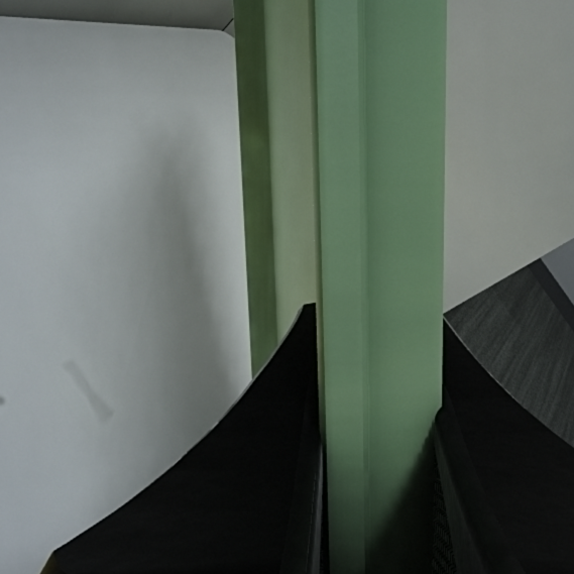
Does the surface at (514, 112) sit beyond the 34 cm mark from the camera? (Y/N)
Y

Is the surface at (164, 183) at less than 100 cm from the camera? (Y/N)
Y

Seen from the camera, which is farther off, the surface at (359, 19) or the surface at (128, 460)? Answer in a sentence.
Looking at the surface at (359, 19) and the surface at (128, 460), the one further back is the surface at (128, 460).

